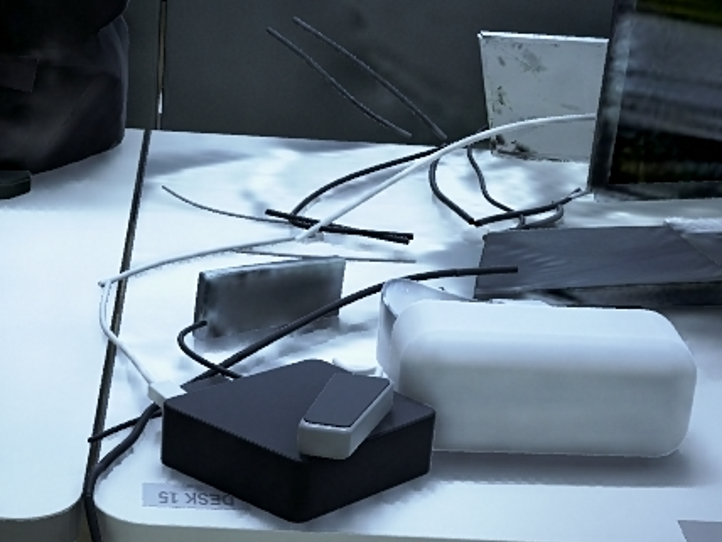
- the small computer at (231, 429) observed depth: 1.05 m
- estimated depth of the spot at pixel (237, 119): 1.75 m
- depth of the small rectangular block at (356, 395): 1.06 m
